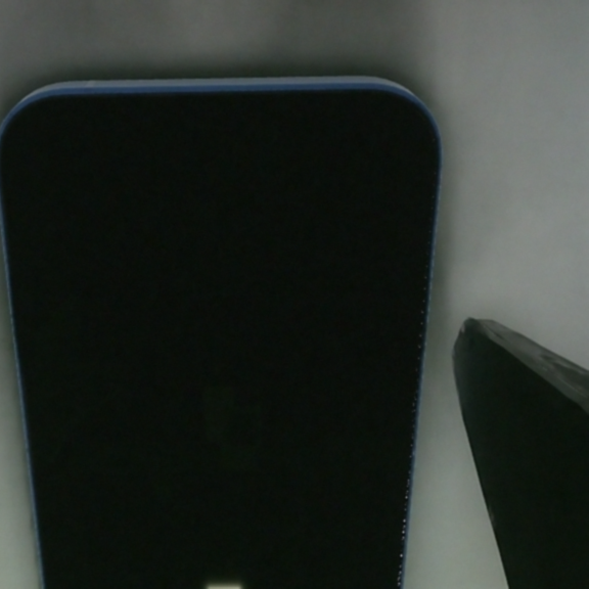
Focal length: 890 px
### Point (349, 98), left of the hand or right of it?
I'm going with right.

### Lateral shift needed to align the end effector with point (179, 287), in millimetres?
Something like 2mm left.

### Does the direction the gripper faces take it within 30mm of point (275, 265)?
yes

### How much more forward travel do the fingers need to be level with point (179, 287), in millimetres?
Roughly 8mm ahead of the tips.

